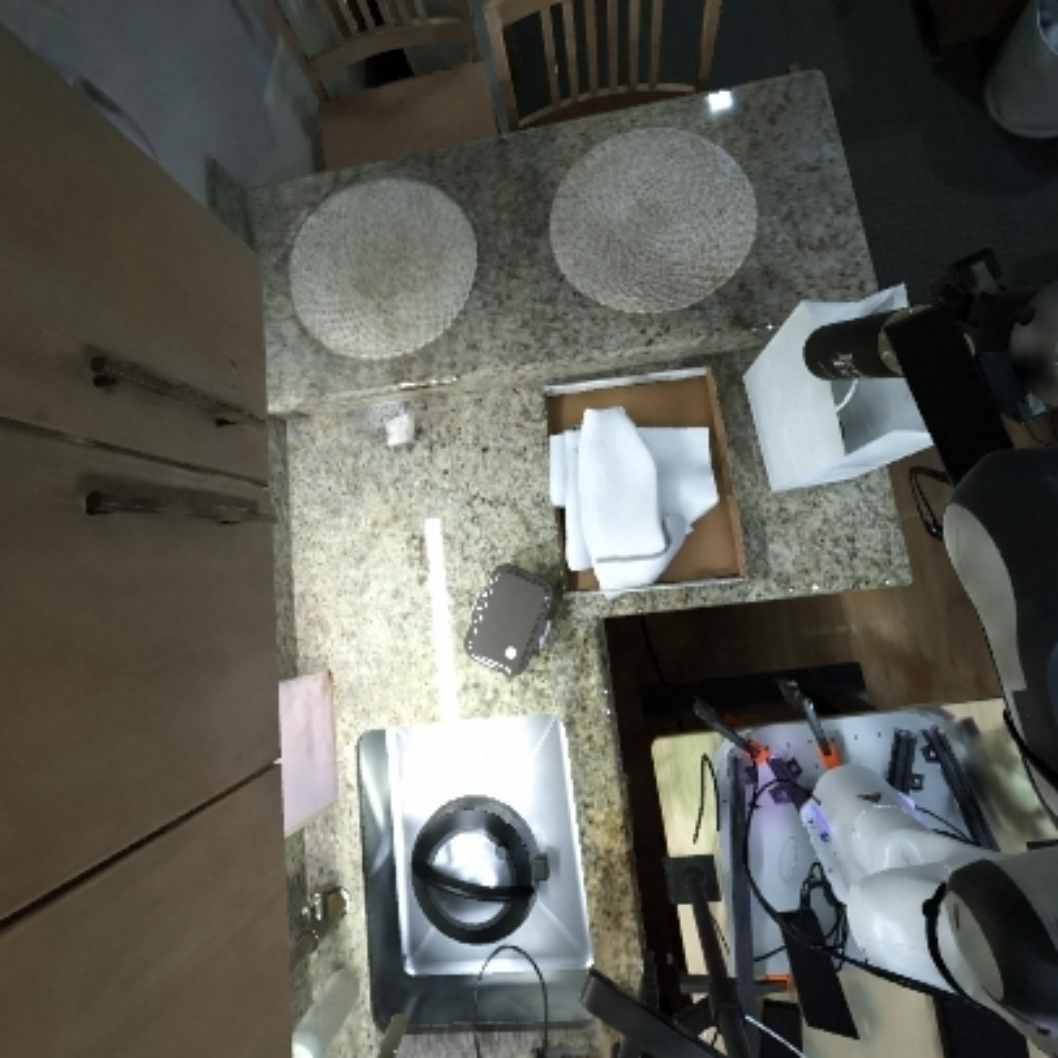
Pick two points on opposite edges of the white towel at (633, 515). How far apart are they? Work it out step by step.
Actual span: about 31.0 cm
Opposite edges: (623, 412), (640, 585)
Apparent span = sqrt((640 - 623)^2 + (585 - 412)^2) = 174 px
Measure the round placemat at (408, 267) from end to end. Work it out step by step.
Actual span: about 39.2 cm
Opposite edges: (287, 267), (476, 267)
Apparent span = 476 - 287 = 189 px
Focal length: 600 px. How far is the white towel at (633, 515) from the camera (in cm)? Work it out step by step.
Distance = focal length * actual span / apparent span = 600 * 31.0 / 174 = 106.9 cm
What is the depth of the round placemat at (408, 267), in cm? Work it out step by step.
Distance = focal length * actual span / apparent span = 600 * 39.2 / 189 = 124.4 cm
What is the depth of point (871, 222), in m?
2.054
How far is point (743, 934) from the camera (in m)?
1.066
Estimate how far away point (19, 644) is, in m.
0.351
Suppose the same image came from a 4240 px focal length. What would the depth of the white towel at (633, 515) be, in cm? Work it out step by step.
Distance = focal length * actual span / apparent span = 4240 * 31.0 / 174 = 755.4 cm
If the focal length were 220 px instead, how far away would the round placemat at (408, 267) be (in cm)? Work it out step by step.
Distance = focal length * actual span / apparent span = 220 * 39.2 / 189 = 45.6 cm
